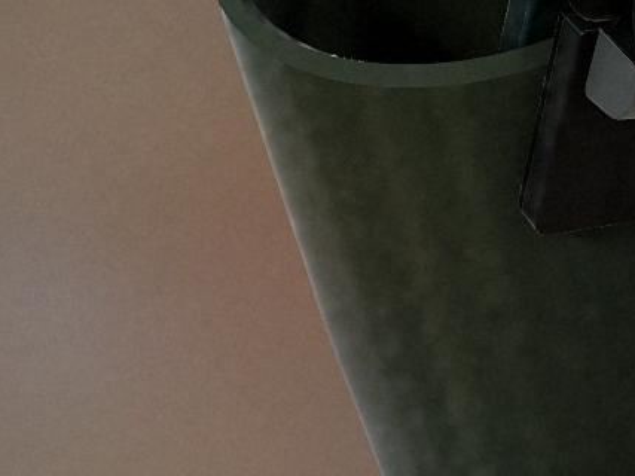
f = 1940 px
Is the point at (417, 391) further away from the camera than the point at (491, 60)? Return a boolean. True
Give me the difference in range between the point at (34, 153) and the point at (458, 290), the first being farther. ~41.2 centimeters.
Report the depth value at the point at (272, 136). ~33.3 centimeters.
